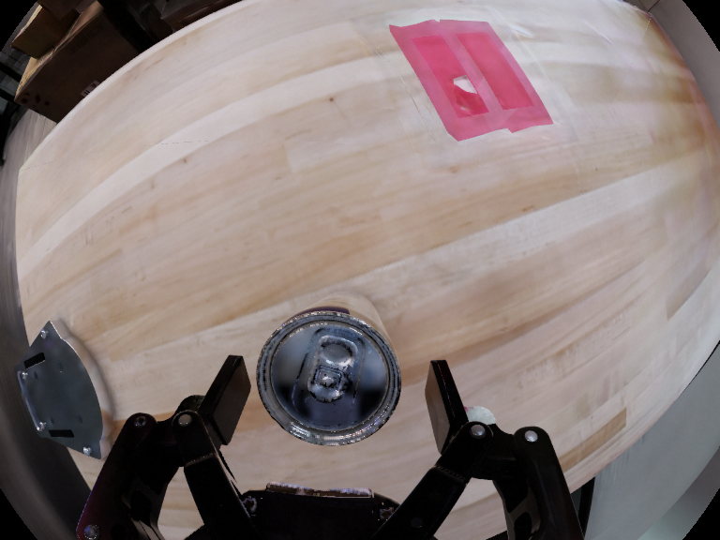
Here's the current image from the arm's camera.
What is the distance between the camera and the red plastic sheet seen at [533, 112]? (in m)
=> approximately 0.232 m
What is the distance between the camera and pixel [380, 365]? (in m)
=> approximately 0.098 m
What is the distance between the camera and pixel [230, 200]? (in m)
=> approximately 0.232 m
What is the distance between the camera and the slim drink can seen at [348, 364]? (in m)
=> approximately 0.096 m
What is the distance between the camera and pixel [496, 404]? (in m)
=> approximately 0.227 m
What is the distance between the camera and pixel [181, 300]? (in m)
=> approximately 0.229 m
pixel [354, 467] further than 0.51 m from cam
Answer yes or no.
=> no
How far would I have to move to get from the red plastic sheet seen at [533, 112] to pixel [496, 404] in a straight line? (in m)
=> approximately 0.292 m
